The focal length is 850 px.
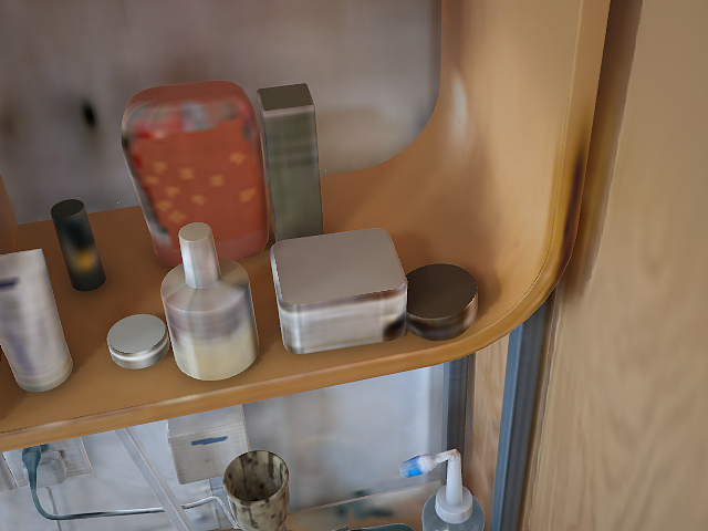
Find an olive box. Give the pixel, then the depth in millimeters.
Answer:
(299, 208), 685 millimeters

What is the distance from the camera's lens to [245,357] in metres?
0.593

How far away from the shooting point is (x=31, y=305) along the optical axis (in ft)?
1.841

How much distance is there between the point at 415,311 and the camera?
0.612m

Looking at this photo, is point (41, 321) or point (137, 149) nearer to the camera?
point (41, 321)

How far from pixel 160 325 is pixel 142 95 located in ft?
0.560

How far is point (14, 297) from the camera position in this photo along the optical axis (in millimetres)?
556

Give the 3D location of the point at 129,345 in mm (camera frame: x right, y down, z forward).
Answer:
(-159, 57, 605)

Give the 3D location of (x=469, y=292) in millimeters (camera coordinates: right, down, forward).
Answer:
(84, 20, 618)

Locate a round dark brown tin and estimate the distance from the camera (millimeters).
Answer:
[448, 302], 614 millimeters

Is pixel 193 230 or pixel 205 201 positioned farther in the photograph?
pixel 205 201

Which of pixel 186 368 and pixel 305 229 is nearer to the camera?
pixel 186 368

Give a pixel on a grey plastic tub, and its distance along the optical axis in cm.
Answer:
[325, 302], 58.4 cm

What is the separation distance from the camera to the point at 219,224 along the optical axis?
2.209 feet

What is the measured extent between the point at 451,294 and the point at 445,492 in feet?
1.233

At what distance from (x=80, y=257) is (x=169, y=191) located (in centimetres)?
8.8

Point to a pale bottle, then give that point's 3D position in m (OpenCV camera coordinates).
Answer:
(199, 301), at (-0.101, 0.024, 0.557)

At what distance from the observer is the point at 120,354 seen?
60.1 cm

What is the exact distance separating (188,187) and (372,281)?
0.533 feet

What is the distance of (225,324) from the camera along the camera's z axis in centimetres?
56.5

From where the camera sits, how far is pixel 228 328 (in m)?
0.568

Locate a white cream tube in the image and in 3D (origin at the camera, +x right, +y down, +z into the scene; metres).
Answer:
[30, 318], at (-0.215, 0.035, 0.564)
